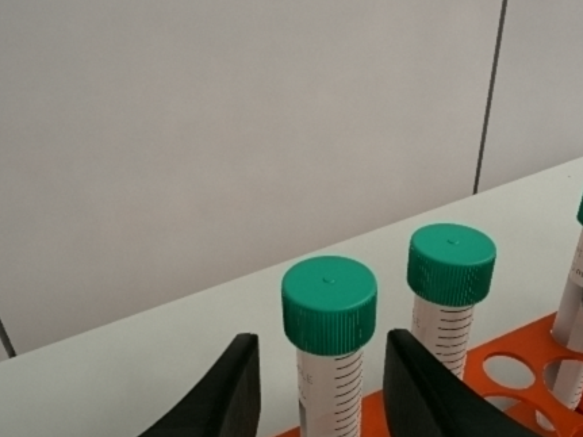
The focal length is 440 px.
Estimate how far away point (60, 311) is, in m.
0.28
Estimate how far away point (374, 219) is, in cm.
40.1
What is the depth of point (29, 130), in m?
0.24
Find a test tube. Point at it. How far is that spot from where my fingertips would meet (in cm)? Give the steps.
Where the fingertips would meet: pixel (322, 359), depth: about 12.1 cm
Test tube: pixel (332, 434), depth: about 11.4 cm
Forward = object depth - fingertip depth = 11.4 - 12.1 = -0.7 cm
Right of the fingertips: about 0.2 cm
Down from the fingertips: about 1.7 cm
Total distance = sqrt(forward^2 + right^2 + down^2) = sqrt((-0.7)^2 + 0.2^2 + 1.7^2) = 1.8 cm
